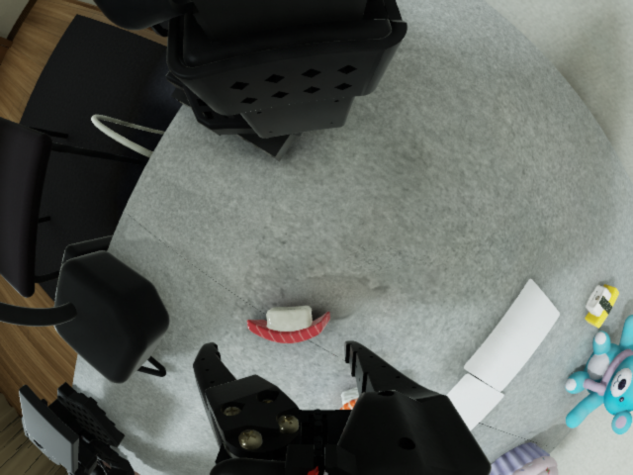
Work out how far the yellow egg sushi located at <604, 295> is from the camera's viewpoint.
159 millimeters.
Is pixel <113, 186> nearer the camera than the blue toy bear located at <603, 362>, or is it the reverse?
The blue toy bear located at <603, 362>.
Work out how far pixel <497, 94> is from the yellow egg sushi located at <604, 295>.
207 millimeters.
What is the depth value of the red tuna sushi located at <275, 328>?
158 millimeters.
